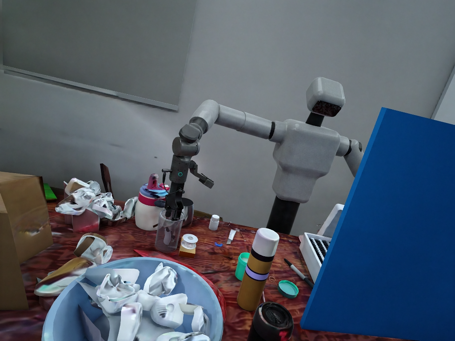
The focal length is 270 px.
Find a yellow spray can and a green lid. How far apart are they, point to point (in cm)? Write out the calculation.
Yellow spray can: at (257, 276), depth ~ 72.1 cm
Green lid: at (290, 291), depth ~ 87.0 cm
Offset in the image plane ~ 16.5 cm
Depth offset = 87.0 - 72.1 = 14.9 cm
Distance = sqrt(offset in the image plane**2 + depth offset**2) = sqrt(16.5**2 + 14.9**2) = 22.2 cm
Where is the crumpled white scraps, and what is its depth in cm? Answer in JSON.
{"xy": [120, 313], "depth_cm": 52.5}
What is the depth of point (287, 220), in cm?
135.9
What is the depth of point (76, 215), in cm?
88.2
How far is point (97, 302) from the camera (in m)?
0.526
